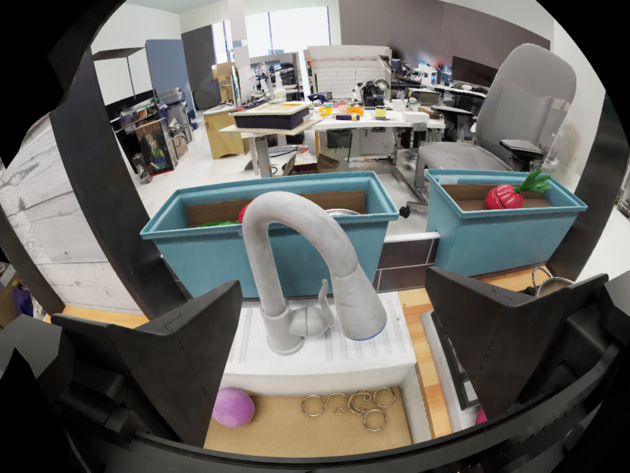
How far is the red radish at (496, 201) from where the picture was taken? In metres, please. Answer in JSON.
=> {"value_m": 0.253}
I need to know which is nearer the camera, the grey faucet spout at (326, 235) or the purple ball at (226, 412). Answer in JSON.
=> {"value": "grey faucet spout"}
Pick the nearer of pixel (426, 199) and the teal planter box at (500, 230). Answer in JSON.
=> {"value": "teal planter box at (500, 230)"}
